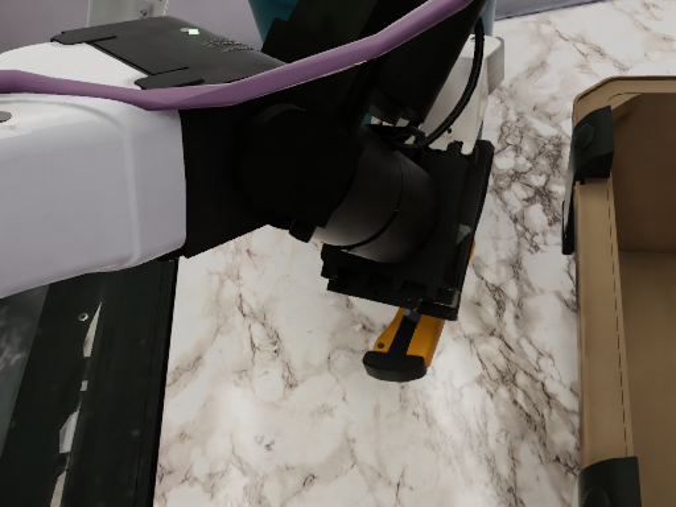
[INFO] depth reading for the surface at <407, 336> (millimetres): 431
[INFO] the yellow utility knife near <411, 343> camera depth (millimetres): 427
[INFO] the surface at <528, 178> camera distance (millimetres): 725
